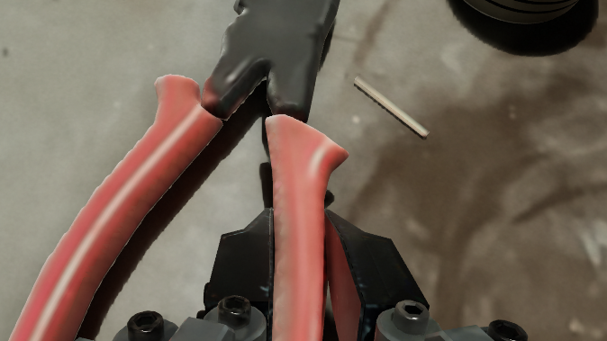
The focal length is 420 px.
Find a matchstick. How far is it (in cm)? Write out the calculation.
Location: (387, 103)
Endpoints: (354, 78), (427, 134)
Span in pixels = √((427 - 354)² + (134 - 78)²) = 92 px
Real span ≈ 3.4 cm
Depth = focal length · real span / span in pixels = 420 · 3.4 / 92 = 15.5 cm
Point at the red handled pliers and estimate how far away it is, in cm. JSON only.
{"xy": [63, 299], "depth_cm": 11.6}
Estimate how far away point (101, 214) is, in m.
0.123
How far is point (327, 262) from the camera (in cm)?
11.6
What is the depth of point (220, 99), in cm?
13.4
